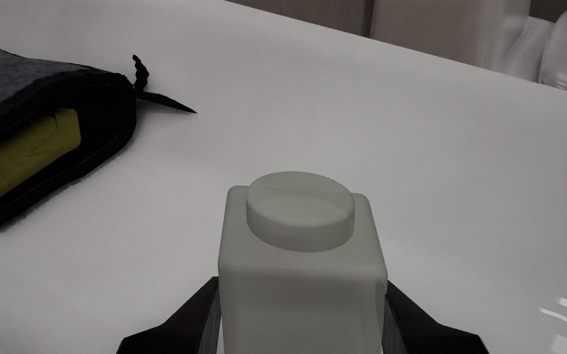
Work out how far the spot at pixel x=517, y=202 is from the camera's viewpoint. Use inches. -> 7.0 inches
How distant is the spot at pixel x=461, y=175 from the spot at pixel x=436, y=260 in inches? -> 1.0 inches
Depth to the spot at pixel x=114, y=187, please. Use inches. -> 8.4 inches
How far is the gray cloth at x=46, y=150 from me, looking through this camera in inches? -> 8.0 inches
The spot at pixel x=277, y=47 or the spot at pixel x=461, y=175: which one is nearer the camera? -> The spot at pixel x=461, y=175
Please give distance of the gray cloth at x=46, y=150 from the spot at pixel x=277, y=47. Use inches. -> 3.4 inches
